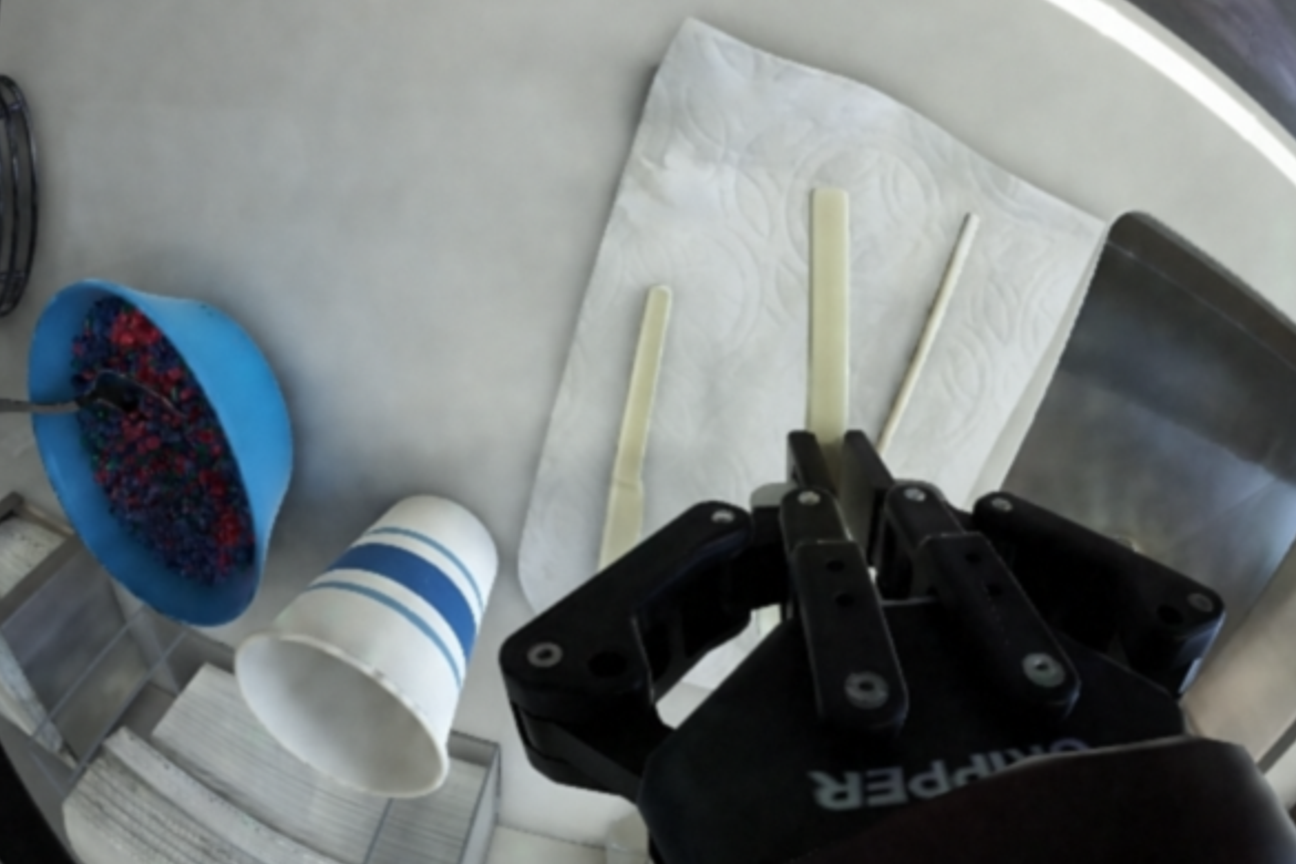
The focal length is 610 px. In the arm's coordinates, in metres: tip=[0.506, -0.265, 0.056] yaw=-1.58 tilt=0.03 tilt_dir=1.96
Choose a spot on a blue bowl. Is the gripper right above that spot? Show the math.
Blue bowl: at (249, 379)
Where the gripper would land: (793, 380)
Gap right in the picture ≈ -0.226 m
Gap up in the picture ≈ 0.019 m
Picture right, in the arm's axes = (cos(yaw), sin(yaw)) = (cos(-1.58), sin(-1.58)) = (-0.009, -1.000)
Picture up, in the arm's axes = (-sin(yaw), cos(yaw)) = (1.000, -0.009)
Move = gap right * picture right + gap up * picture up = -0.226 * (-0.009, -1.000) + 0.019 * (1.000, -0.009) = (0.021, 0.226) m
New position = tip + move = (0.506, -0.265) + (0.021, 0.226) = (0.527, -0.039) m
Distance to move = sqrt(0.021^2 + 0.226^2) = 0.227 m
Lined up (within 0.02 m)? 0.227 >= 0.02, so no
